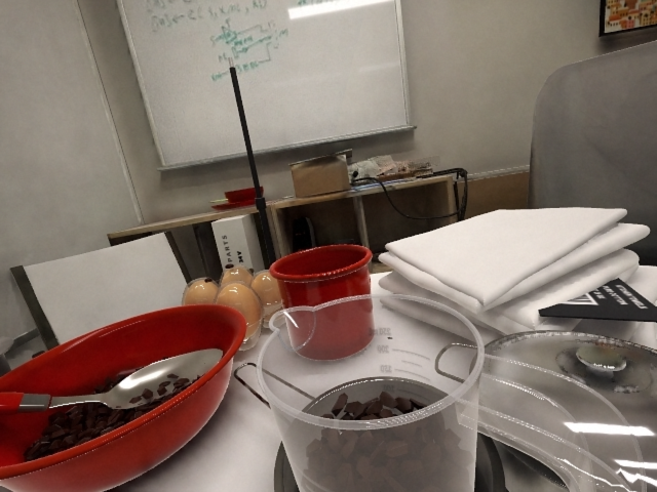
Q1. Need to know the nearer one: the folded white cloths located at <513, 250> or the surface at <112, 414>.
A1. The surface at <112, 414>.

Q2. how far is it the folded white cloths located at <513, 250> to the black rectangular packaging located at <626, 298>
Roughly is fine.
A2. ~3 in.

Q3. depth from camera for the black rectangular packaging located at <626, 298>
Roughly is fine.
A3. ~8 in.

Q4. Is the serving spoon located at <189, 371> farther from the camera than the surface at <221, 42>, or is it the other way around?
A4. The surface at <221, 42>.

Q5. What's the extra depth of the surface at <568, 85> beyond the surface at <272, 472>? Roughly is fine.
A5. ~28 in.

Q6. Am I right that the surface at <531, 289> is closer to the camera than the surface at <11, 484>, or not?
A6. No.

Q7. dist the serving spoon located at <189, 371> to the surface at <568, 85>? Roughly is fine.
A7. ~46 in.

